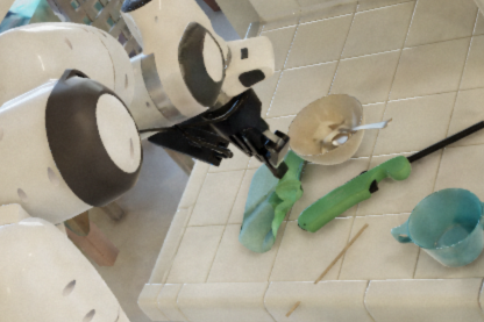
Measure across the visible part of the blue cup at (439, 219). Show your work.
Actual span ≈ 9.7 cm
Endpoints: (415, 207), (483, 242)
Apparent span = sqrt((483 - 415)^2 + (242 - 207)^2) = 76 px
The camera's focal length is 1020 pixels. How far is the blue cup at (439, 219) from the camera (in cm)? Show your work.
Depth = focal length * actual span / apparent span = 1020 * 9.7 / 76 = 130.2 cm
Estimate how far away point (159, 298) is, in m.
1.601
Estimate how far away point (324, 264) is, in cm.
145.7
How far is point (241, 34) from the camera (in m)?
1.954
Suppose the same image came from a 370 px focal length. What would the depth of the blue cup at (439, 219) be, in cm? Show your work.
Depth = focal length * actual span / apparent span = 370 * 9.7 / 76 = 47.2 cm
